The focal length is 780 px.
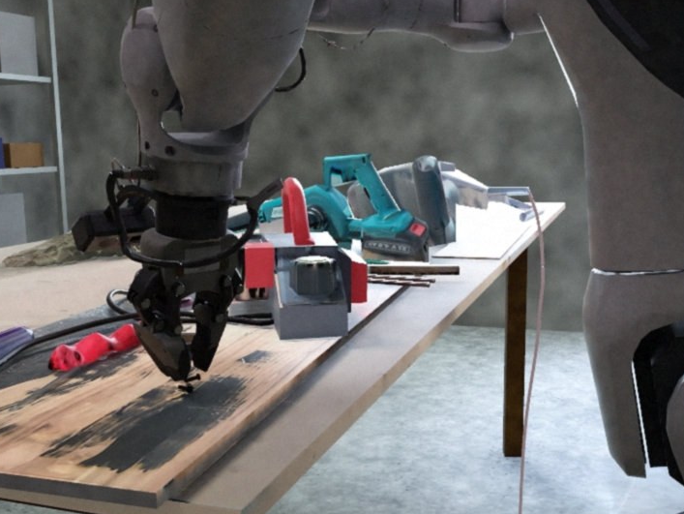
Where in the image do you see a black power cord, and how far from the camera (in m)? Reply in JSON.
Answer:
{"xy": [24, 347], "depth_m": 0.771}

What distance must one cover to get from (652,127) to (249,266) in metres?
0.45

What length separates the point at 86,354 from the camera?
2.454ft

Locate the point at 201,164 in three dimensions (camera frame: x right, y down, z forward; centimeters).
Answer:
(-10.3, -6.8, 57.1)

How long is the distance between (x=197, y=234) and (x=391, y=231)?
0.80 m

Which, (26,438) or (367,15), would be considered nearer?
(26,438)

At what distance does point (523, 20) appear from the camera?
108.5 cm

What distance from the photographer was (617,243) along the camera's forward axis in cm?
69.5

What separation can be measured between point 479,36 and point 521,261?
1.46m

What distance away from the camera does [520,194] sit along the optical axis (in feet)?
5.25

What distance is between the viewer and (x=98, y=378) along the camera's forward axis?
2.297ft

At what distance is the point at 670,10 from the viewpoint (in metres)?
0.61

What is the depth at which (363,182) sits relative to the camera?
54.96 inches

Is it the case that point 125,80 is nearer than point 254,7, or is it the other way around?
point 254,7

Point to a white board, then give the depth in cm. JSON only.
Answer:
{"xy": [502, 239], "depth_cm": 166.4}

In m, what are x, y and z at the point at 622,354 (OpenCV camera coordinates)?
(0.249, 0.087, 0.689)

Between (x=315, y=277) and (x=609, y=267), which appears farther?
(x=315, y=277)

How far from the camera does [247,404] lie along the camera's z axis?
62.8 centimetres

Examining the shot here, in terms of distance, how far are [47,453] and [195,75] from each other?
10.89 inches
